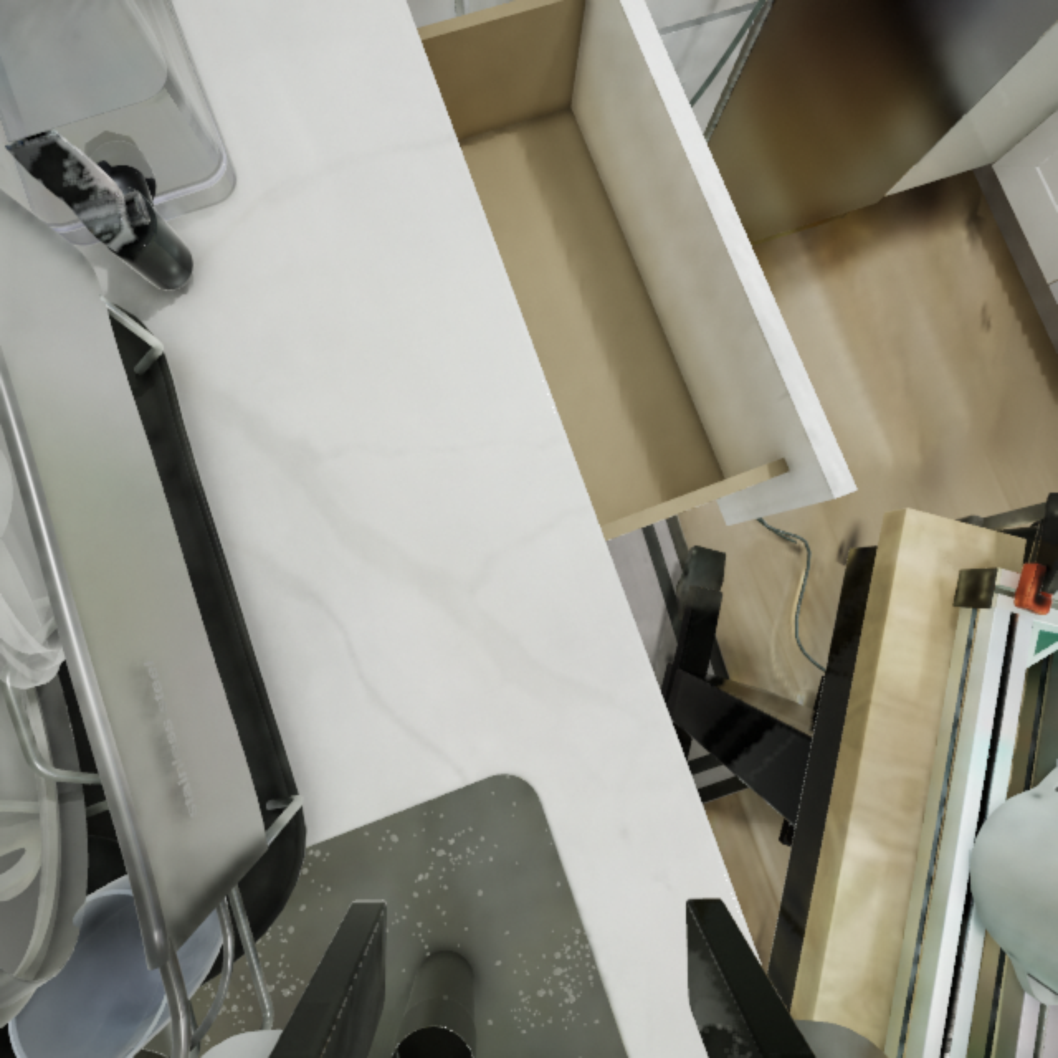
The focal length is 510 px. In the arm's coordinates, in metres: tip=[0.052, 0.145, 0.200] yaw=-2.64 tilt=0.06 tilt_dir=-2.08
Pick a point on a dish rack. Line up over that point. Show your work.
Dish rack: at (164, 777)
Going straight down, the gripper lands at: (516, 715)
Error right in the picture ≈ -0.118 m
Error up in the picture ≈ 0.010 m, ignoring height (the point only appears below the landing spot because of the viewpoint)
Picture right, in the arm's axes = (cos(yaw), sin(yaw)) = (cos(-2.64), sin(-2.64)) = (-0.877, -0.481)
Picture up, in the arm's axes = (-sin(yaw), cos(yaw)) = (0.481, -0.877)
Move = error right × picture right + error up × picture up = -0.118 × (-0.877, -0.481) + 0.010 × (0.481, -0.877) = (0.108, 0.048) m
New position = tip + move = (0.052, 0.145) + (0.108, 0.048) = (0.160, 0.193) m
Length of the move = √(0.108² + 0.048²) = 0.118 m
Lined up to begin with (within 0.02 m)? 0.118 ≥ 0.02, so no
